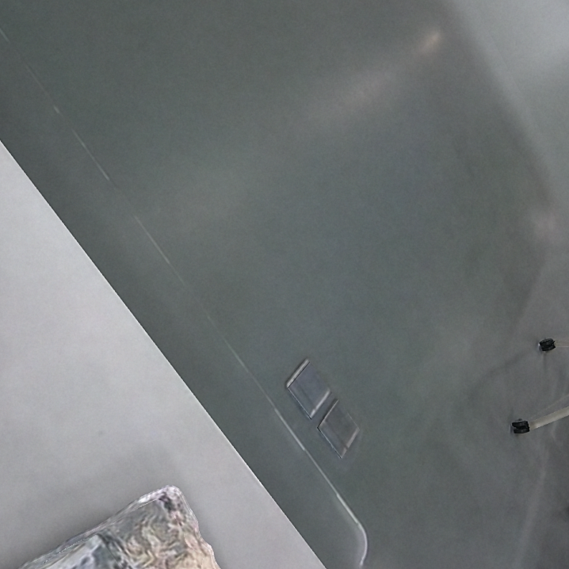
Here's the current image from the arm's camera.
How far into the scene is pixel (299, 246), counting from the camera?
approx. 1.62 m
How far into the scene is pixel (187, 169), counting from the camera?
approx. 1.42 m
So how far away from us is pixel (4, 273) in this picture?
approx. 0.34 m
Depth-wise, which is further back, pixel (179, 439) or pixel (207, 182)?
pixel (207, 182)
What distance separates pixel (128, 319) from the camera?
approx. 0.39 m
